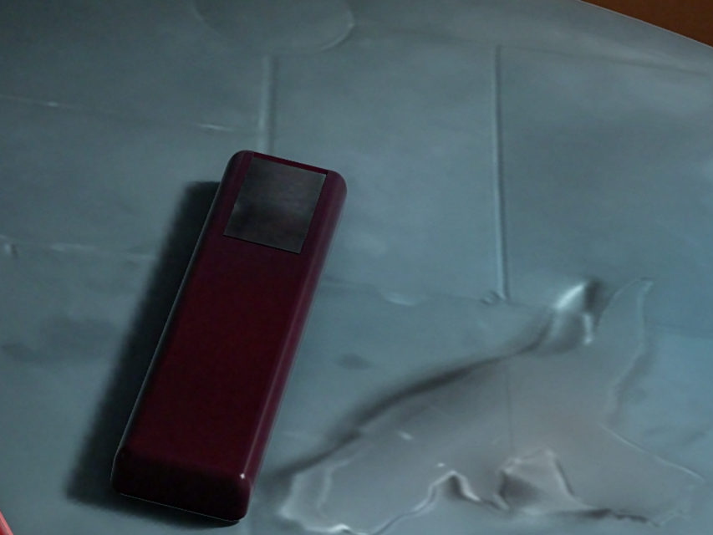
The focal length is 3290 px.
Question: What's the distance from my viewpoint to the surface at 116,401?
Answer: about 3.7 ft

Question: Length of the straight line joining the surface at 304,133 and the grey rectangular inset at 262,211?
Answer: about 0.3 ft

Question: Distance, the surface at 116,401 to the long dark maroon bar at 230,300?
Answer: about 0.2 ft

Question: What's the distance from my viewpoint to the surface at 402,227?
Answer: about 4.1 ft

